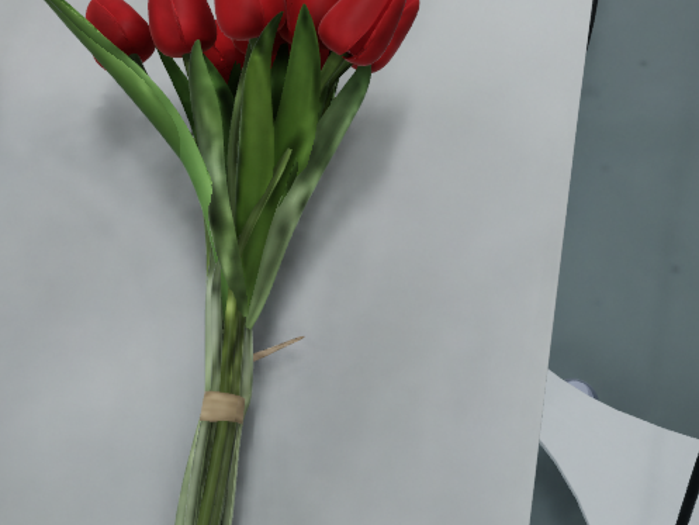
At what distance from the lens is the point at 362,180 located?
0.557m

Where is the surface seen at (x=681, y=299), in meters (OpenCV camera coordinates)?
(0.411, 0.046, 1.318)

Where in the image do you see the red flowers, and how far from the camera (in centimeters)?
(253, 54), 47.0 centimeters

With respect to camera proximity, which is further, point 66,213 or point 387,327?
point 66,213

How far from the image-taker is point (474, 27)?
0.598 metres

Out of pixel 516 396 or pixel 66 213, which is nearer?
pixel 516 396

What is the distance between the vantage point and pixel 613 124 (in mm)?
1451

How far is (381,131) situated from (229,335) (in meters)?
0.153

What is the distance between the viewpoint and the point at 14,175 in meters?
0.582

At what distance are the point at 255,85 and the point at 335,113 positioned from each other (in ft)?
0.138

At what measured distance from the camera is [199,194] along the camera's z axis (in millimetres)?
497

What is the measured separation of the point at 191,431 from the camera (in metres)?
0.502

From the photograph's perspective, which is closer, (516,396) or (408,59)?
(516,396)

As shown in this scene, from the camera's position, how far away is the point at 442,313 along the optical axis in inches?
20.32

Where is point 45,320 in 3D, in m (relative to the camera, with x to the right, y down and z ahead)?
(-0.147, 0.027, 0.538)

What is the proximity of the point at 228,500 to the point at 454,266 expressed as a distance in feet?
0.506

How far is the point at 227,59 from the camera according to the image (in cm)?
53.8

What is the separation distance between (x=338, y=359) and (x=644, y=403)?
2.746 feet
